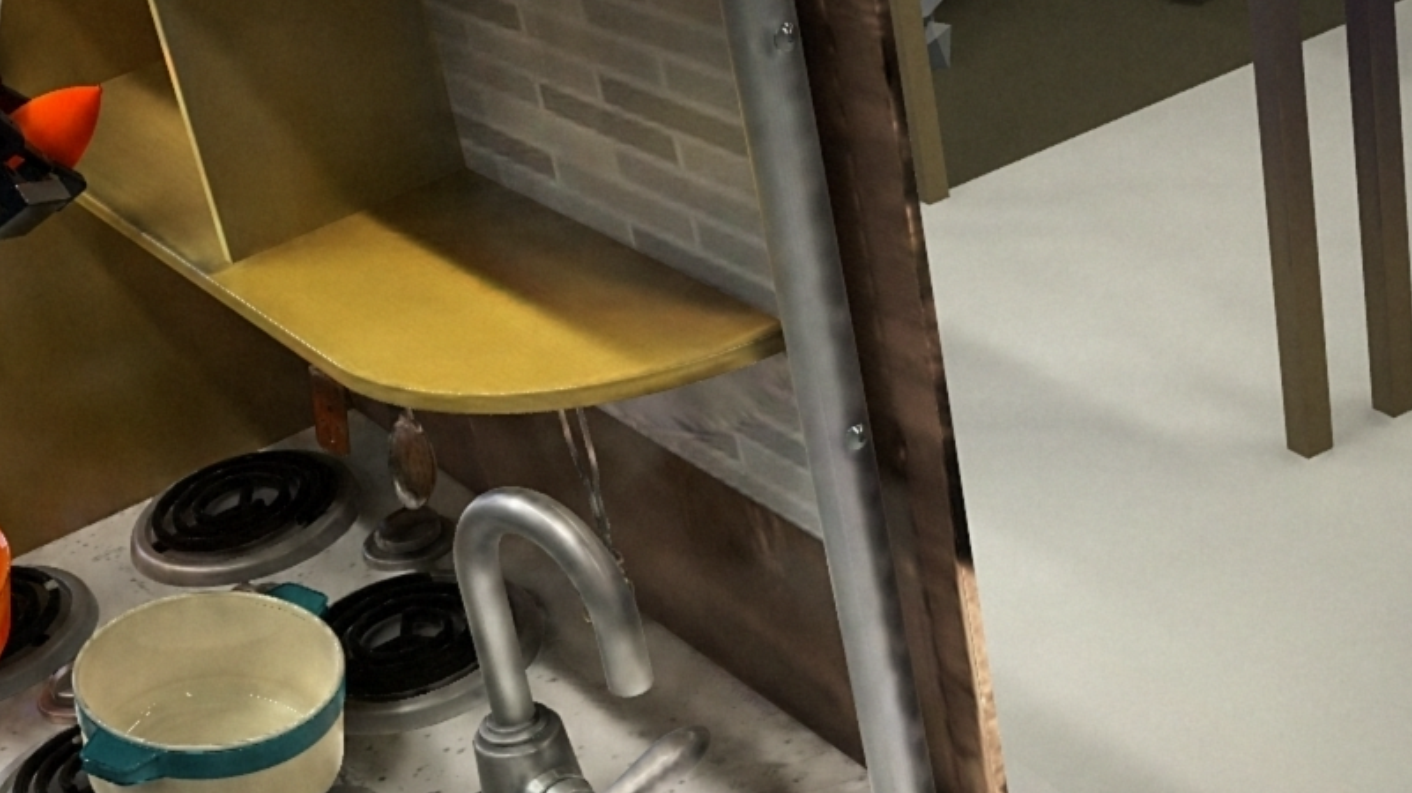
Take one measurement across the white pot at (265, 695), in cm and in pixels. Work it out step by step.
True size ≈ 11.8 cm
Edges: (81, 730), (343, 702)
Size in the image = √((343 − 81)² + (730 − 702)²) = 263 px
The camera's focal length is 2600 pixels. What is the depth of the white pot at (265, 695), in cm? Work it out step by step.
Distance from the camera = focal length × true size / size in the image = 2600 × 11.8 / 263 = 116.7 cm
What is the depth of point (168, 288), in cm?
148.1
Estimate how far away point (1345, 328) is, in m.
2.558
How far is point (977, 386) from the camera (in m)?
2.619
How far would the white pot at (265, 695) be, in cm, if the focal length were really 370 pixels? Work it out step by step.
Distance from the camera = focal length × true size / size in the image = 370 × 11.8 / 263 = 16.6 cm
